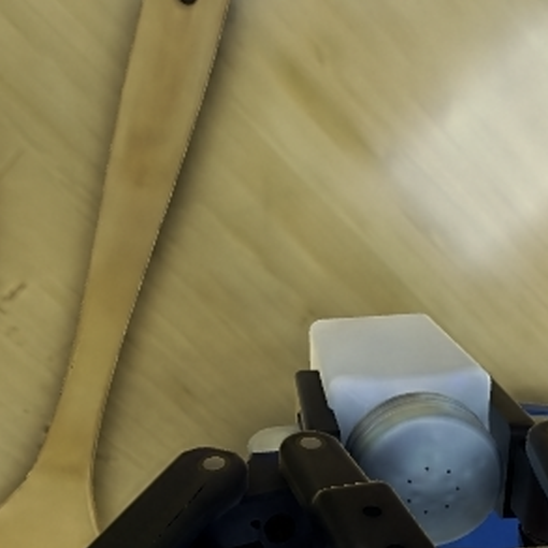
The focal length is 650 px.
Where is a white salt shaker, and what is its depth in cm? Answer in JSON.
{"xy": [354, 378], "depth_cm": 13.9}
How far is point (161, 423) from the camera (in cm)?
25.0
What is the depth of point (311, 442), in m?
0.122
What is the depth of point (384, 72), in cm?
20.8
